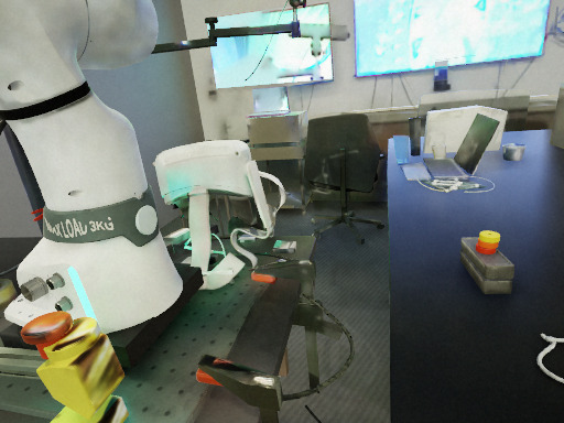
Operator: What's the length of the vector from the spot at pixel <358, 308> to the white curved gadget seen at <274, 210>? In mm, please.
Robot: 1309 mm
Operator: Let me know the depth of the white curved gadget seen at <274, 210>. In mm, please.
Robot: 641 mm
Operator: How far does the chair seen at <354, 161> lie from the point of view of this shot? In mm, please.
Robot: 2046 mm
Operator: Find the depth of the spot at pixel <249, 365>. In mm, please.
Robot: 388 mm
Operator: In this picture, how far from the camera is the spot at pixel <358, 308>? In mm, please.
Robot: 1773 mm
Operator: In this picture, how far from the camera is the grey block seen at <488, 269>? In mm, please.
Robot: 610 mm
